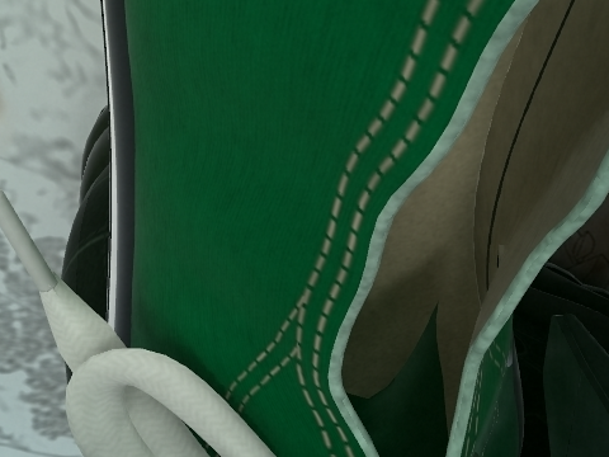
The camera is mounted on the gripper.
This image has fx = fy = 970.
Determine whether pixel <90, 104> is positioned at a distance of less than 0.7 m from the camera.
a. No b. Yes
b
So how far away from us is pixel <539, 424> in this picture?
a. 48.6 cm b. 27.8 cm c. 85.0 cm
b
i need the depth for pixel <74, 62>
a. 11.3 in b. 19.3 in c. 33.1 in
a
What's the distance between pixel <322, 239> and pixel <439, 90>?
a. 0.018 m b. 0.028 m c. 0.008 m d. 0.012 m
b
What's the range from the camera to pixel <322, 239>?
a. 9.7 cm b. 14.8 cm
a
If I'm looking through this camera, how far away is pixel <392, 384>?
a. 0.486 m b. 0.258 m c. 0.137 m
c
